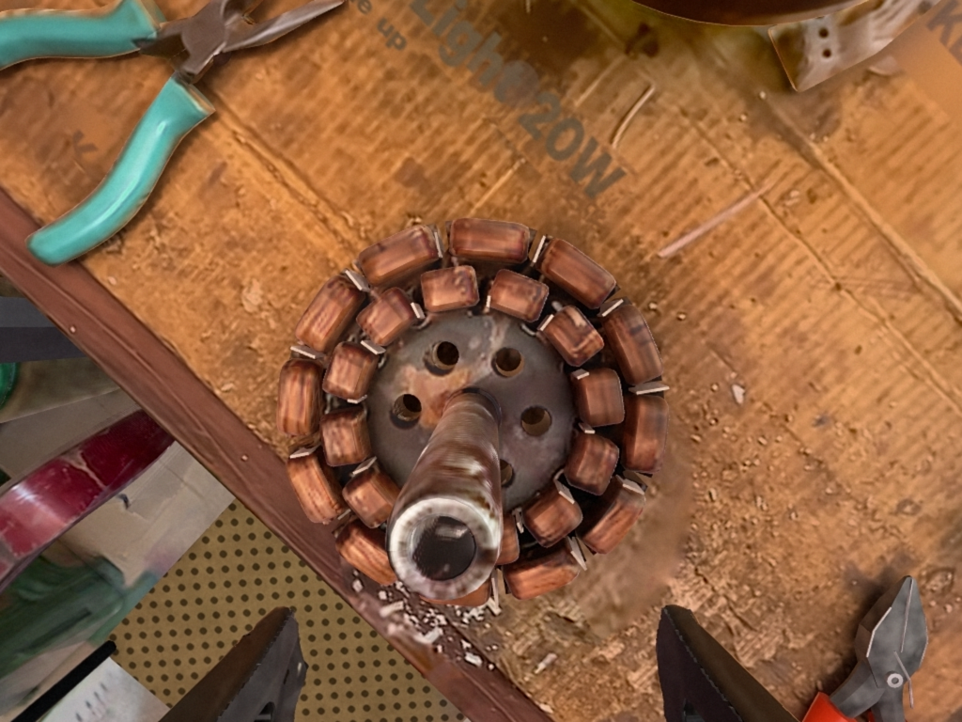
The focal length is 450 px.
Should you shift left or right to be lined up with the surface at (740, 22)?
=> right
Would the gripper still be short of the teal long nose pliers located at (154, 151) after advancing 30 centimeters in the direction it points? Reply YES or NO.
=> NO
Tell me whether the jaws would still fall short of the orange handled wire cutters located at (905, 645) once pushed 8 centimeters along their axis. Reply YES or NO.
=> NO
What up/down adjustment of the end effector, in its own frame, centers it on the teal long nose pliers located at (154, 151)?
=> 9 centimeters up
Work out how far the gripper fingertips are from the surface at (389, 282).
=> 10 centimeters
Where does the teal long nose pliers located at (154, 151) sit, left or right, with respect to the gripper?
=> left
quick one: wrist camera frame, up or down for the fingers to point at the orange handled wire cutters located at (905, 645)
=> down
